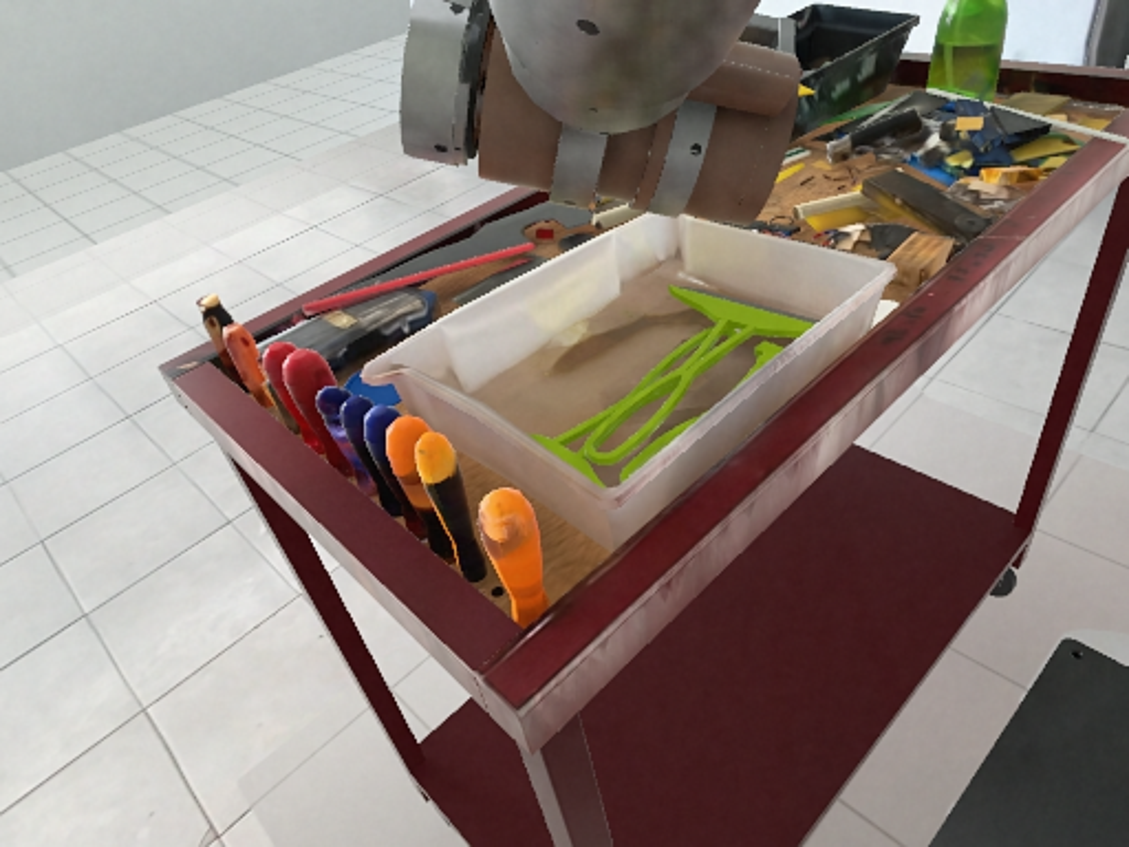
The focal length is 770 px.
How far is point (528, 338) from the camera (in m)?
0.662
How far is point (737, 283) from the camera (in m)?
0.687
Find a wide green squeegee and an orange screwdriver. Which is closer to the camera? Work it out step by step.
Wide green squeegee: pixel (777, 323), depth ≈ 61.8 cm
Orange screwdriver: pixel (514, 541), depth ≈ 38.3 cm
Depths: 38.3 < 61.8
Answer: orange screwdriver
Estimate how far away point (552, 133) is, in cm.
27.2
